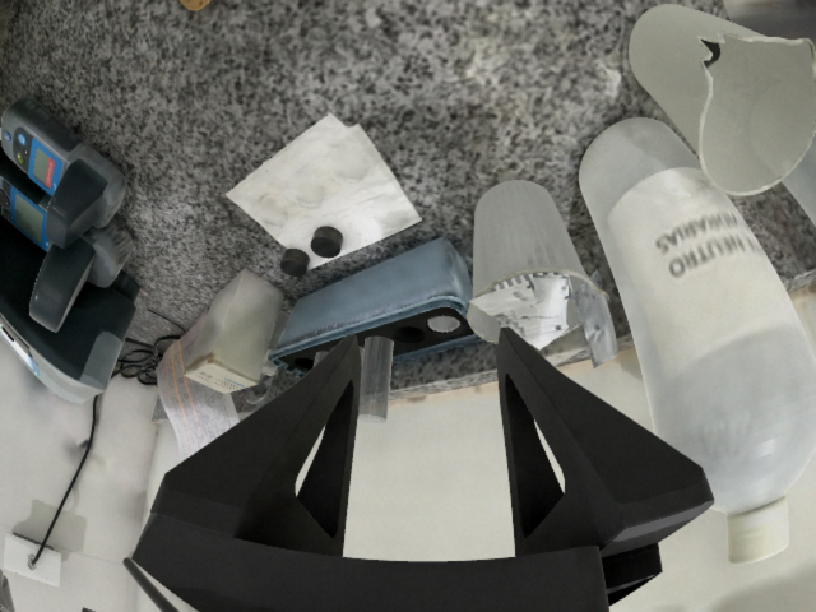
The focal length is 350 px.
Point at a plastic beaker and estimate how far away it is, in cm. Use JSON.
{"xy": [742, 154], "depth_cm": 11.3}
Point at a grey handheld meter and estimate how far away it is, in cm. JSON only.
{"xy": [61, 145], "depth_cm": 16.1}
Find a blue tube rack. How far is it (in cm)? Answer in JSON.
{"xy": [397, 314], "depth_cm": 24.0}
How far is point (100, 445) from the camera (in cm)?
48.4
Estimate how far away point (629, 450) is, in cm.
4.6
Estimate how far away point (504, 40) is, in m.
0.148
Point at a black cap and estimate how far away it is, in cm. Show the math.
Location: (325, 235)
Opposite edges: (312, 237), (341, 246)
Span in the image = sqrt((341 - 312)^2 + (246 - 237)^2) = 30 px
Physical span: about 2.4 cm
Depth = focal length * physical span / span in the image = 350 * 2.4 / 30 = 28.0 cm
